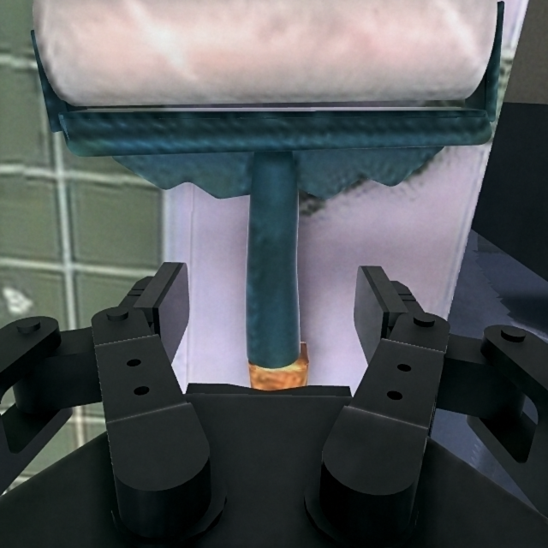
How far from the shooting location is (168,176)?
0.198 metres

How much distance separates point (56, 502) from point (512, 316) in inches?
17.99

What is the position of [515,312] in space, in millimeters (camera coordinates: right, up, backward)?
(234, -37, -452)

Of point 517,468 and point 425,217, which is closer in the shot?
point 517,468

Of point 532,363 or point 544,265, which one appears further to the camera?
point 544,265

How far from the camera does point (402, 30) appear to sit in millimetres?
160

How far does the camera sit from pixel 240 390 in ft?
0.289

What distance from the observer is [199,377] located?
0.872 ft

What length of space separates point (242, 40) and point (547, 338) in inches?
15.31

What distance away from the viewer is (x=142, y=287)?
140mm

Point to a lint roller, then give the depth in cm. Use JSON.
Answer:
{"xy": [336, 50], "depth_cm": 16.3}

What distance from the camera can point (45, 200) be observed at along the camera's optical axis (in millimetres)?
229

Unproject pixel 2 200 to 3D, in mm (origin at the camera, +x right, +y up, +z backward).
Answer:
(-133, 36, -228)

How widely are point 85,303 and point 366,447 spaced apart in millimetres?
219

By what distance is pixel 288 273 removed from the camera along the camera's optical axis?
21.1 cm

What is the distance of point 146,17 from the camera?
15.9 centimetres

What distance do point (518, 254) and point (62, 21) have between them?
419 mm

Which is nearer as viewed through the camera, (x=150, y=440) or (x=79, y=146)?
(x=150, y=440)
